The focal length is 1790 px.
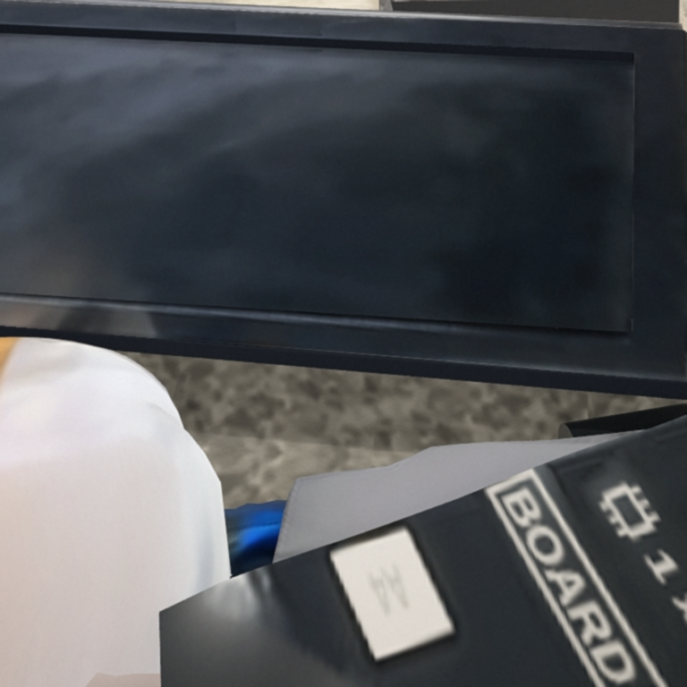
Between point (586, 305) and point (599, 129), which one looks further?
point (599, 129)

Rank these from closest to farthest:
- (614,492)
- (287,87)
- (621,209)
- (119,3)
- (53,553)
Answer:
(53,553), (614,492), (621,209), (287,87), (119,3)

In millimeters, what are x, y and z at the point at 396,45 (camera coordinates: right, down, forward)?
(29, -164, 982)

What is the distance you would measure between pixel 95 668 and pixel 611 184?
375 millimetres

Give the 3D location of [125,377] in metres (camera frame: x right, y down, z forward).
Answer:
(-0.092, 0.014, 0.757)

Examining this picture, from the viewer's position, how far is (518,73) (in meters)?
0.963

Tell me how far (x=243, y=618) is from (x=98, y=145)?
1.117 feet

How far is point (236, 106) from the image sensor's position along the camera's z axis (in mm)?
950

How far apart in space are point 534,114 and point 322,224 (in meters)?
0.141

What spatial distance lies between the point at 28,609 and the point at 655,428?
10.62 inches

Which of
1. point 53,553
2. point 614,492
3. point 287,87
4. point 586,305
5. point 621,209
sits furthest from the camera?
point 287,87

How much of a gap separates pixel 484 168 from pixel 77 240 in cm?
20.6

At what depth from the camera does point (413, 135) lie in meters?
0.923

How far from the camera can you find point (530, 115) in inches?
36.72

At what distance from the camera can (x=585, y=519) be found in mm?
710

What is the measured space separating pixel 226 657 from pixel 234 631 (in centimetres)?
1.2

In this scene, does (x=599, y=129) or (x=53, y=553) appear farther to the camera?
(x=599, y=129)

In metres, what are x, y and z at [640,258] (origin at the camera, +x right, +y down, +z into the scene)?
(0.138, -0.040, 0.830)

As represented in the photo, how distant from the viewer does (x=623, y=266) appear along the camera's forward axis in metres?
0.837

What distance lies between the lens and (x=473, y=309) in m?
0.818

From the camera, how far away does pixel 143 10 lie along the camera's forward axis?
101.6cm

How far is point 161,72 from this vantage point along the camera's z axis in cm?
97.7
